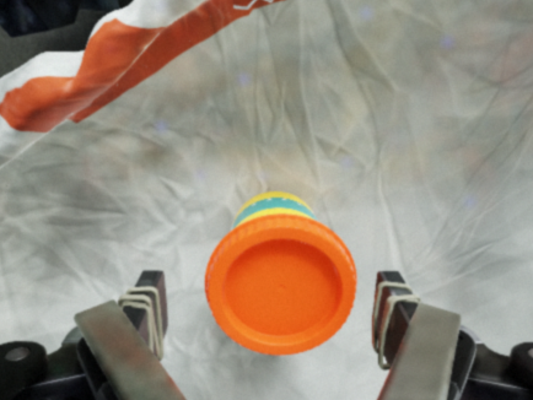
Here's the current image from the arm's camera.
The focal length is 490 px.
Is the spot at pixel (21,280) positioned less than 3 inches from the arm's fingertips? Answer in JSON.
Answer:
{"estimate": false}
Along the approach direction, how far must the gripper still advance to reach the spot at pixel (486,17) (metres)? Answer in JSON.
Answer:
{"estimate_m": 0.039}
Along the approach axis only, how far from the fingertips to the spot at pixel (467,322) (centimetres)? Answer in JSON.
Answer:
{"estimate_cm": 4.3}
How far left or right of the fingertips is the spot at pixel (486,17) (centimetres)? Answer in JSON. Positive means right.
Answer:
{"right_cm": 7.9}
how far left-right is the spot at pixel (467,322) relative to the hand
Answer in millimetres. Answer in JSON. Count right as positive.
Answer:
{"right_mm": 95}
